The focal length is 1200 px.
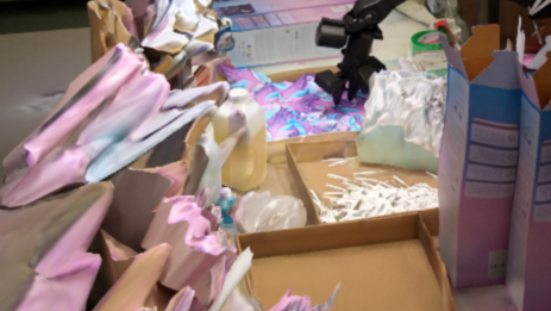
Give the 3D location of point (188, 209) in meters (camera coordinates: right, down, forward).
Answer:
(-0.150, 0.093, 2.084)

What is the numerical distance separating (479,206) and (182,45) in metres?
0.846

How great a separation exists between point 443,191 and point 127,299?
0.616 meters

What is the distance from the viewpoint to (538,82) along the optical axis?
2.044 metres

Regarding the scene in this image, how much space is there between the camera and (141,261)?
2.032 m

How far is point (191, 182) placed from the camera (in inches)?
94.49

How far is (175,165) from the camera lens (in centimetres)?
216.5

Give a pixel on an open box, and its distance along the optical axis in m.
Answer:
(531, 253), 2.067 m

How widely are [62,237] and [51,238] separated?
0.019m

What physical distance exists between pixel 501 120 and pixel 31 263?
2.754 ft

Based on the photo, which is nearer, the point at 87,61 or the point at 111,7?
the point at 111,7

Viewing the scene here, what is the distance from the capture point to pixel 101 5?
242.7 cm

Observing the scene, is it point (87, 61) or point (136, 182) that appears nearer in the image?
point (136, 182)

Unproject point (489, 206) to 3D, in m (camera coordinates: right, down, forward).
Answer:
(0.379, 0.090, 2.136)

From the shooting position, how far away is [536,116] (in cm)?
197.0

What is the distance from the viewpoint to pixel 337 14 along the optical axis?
3.185m

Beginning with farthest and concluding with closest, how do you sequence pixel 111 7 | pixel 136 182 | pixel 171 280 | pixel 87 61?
pixel 87 61 > pixel 111 7 > pixel 136 182 > pixel 171 280

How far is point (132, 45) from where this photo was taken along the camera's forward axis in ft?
8.346
